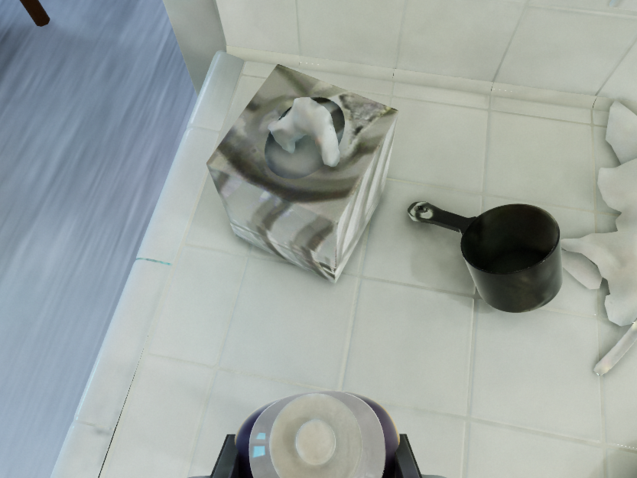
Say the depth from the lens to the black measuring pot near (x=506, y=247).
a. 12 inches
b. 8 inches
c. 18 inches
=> c
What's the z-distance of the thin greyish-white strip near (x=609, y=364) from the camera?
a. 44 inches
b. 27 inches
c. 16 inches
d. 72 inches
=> c
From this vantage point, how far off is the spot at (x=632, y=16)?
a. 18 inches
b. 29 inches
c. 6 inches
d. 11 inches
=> a
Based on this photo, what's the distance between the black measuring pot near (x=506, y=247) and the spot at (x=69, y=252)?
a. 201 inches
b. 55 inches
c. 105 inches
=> b
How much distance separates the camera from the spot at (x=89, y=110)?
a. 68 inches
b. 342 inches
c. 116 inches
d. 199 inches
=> a
